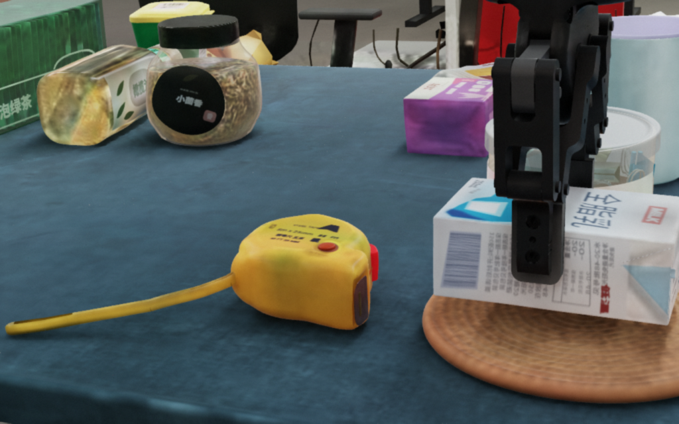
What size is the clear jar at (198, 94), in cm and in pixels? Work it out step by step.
Actual span ~ 9.4 cm
Edges: (146, 101), (261, 87)
Span in pixels = sqrt((261 - 146)**2 + (101 - 87)**2) = 116 px
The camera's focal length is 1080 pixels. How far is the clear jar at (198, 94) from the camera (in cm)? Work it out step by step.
Depth = focal length * actual span / span in pixels = 1080 * 9.4 / 116 = 87.5 cm
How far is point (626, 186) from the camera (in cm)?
59.5
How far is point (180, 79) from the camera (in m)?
0.847
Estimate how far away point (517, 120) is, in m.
0.429
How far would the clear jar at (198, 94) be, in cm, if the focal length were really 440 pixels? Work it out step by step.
Depth = focal length * actual span / span in pixels = 440 * 9.4 / 116 = 35.7 cm
